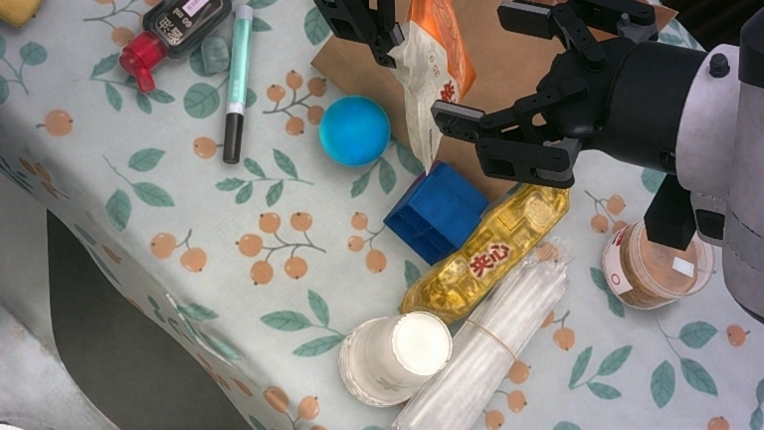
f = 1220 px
Please work out how wide the blue ball seen at (363, 122) is. No need to be exact.
Answer:
I'd estimate 0.06 metres.
Tell me the distance from the camera to the blue block seen at (435, 202). No need to be exact.
Answer:
It's 1.06 metres away.
